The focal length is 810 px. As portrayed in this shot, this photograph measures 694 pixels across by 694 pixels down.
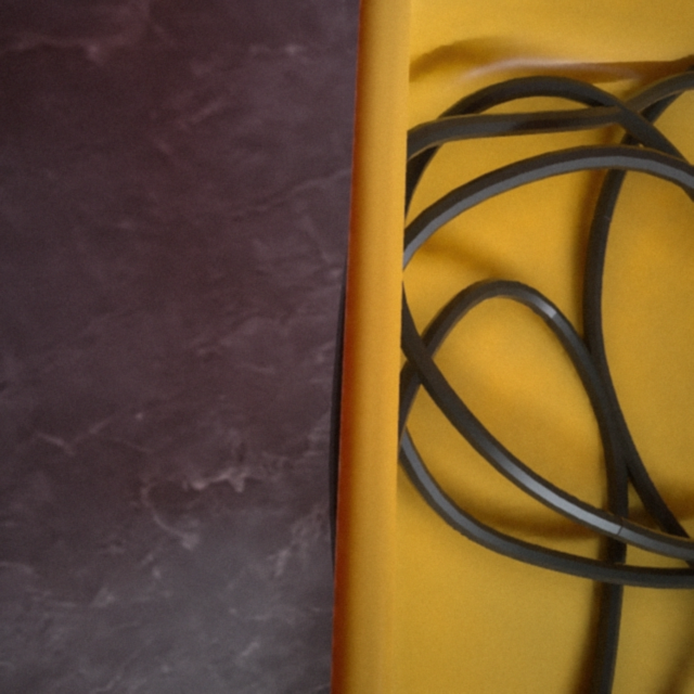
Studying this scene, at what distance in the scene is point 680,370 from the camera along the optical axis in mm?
158

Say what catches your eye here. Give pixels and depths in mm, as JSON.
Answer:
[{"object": "black cable", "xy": [654, 152], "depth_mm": 120}]

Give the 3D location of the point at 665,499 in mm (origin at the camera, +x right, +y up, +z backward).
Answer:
(60, -29, -152)

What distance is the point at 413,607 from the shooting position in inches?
5.49

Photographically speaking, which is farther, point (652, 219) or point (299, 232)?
point (299, 232)

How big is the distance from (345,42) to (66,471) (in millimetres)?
191

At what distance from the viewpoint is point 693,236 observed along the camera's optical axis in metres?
0.164

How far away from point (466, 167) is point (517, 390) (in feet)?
0.145

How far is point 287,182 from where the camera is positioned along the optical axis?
0.994ft

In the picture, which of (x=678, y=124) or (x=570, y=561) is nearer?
(x=570, y=561)

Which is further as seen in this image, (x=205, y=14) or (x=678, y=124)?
(x=205, y=14)

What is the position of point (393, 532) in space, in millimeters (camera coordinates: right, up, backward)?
(4, -18, -76)

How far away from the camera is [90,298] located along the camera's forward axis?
28.4 centimetres

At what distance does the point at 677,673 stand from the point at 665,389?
0.170 ft

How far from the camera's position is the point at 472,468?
146 mm

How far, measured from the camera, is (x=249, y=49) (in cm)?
30.9

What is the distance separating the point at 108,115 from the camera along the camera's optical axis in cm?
29.5

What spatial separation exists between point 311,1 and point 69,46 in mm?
93
